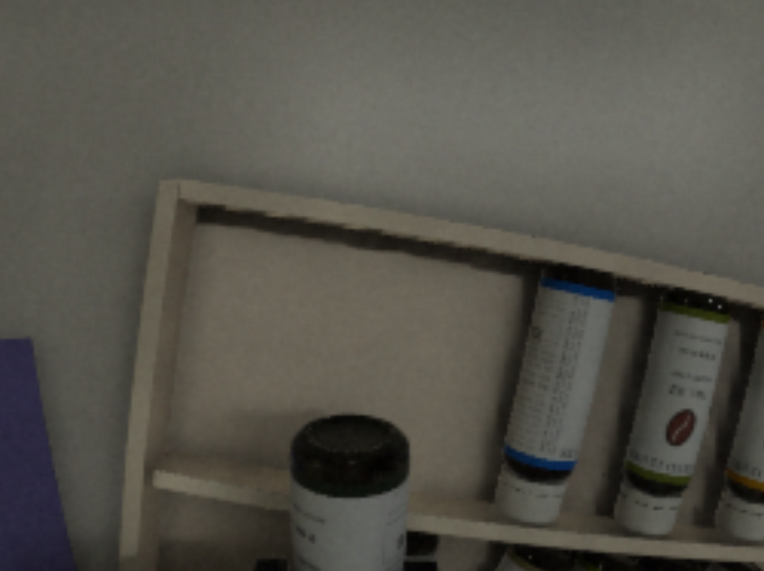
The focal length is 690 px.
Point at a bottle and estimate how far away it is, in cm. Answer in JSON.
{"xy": [356, 554], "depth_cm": 12.7}
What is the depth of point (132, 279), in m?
0.218
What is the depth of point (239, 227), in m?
0.213
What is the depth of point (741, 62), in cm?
20.1
